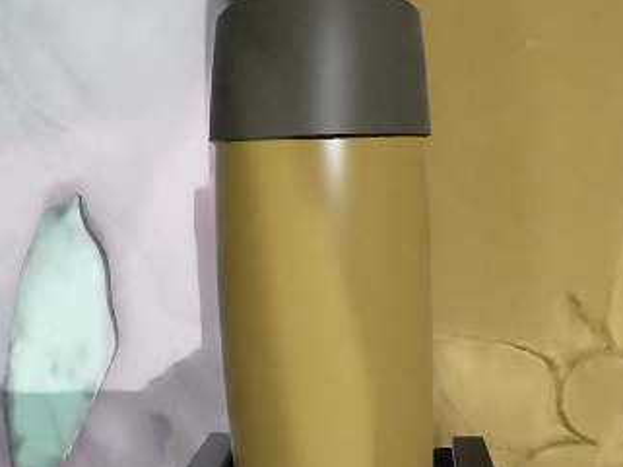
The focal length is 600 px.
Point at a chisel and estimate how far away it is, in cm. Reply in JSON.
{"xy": [309, 272], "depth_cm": 4.8}
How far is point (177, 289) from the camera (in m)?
0.17
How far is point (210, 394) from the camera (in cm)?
18.3
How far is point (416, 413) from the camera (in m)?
0.06
